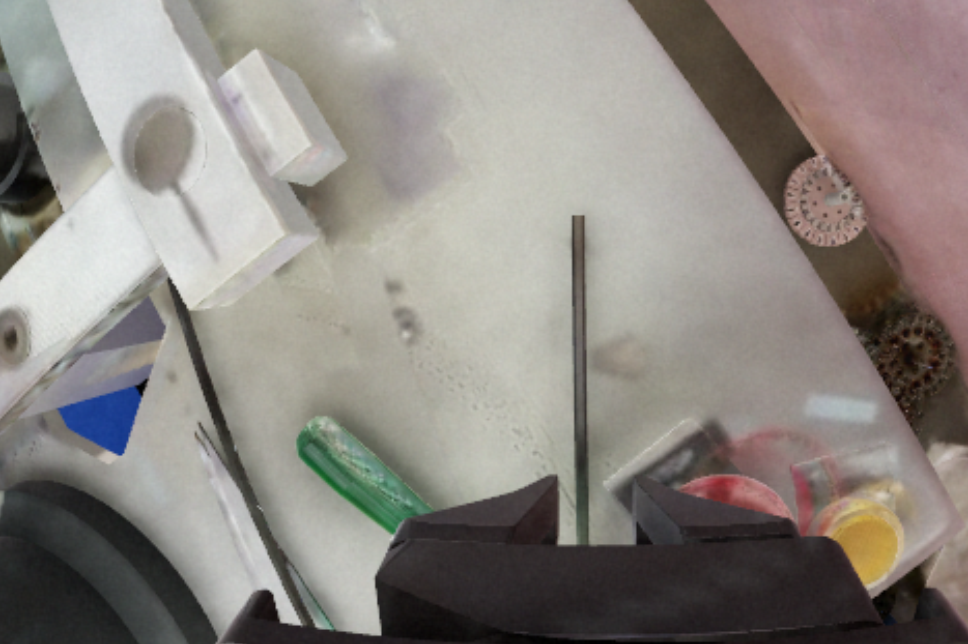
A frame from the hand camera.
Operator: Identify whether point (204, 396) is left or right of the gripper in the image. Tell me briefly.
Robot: Confirmed: left.
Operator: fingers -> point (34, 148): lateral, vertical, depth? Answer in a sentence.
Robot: The fingertips need to go 0.206 meters to the left, 0.095 meters up and 0.044 meters forward.
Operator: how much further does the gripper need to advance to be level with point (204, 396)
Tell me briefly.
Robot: About 0.012 meters, forward only.
